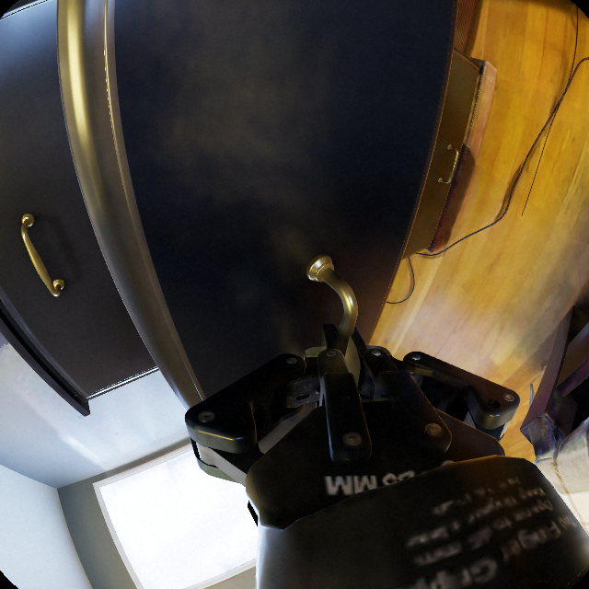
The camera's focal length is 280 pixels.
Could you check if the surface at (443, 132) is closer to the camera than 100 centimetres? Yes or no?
yes
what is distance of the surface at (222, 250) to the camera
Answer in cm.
It's roughly 10.9 centimetres from the lens.
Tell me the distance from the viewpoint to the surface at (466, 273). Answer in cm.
Its depth is about 87.7 centimetres.
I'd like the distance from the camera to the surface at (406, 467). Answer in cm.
Maybe 6.2 centimetres.
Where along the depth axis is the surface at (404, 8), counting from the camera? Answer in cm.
Estimated at 7.1 centimetres.
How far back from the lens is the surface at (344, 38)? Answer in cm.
I'd say 7.4 centimetres.
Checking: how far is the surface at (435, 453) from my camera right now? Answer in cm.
Close to 6.3 centimetres.
